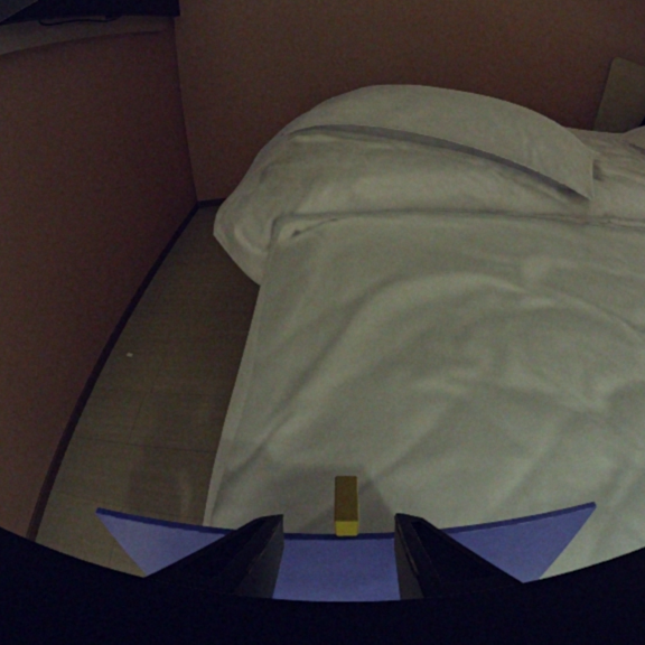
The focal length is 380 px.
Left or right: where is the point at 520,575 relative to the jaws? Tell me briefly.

Right, I think.

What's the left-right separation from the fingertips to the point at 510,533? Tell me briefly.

About 6.0 centimetres to the right.

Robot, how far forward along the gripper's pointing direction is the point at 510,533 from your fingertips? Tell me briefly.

About 1.4 centimetres, forward only.

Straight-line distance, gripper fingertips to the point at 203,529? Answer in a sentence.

I'd put it at 4.9 centimetres.

